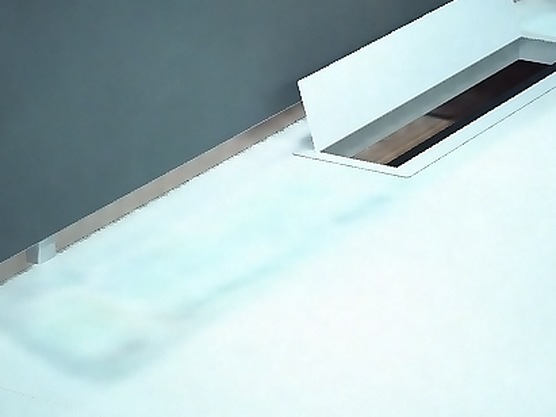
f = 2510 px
The surface at column 514, row 163 — depth? Answer in meters.
About 2.15 m
How far is the surface at column 81, row 80 from where the picture was taken? Answer in meters.
About 1.97 m
What distance is the surface at column 234, row 141 from the camera at? Answer in meters.
About 2.22 m
Where along the depth axis is the surface at column 123, row 228, counting from the camera? Answer in meters.
About 2.04 m
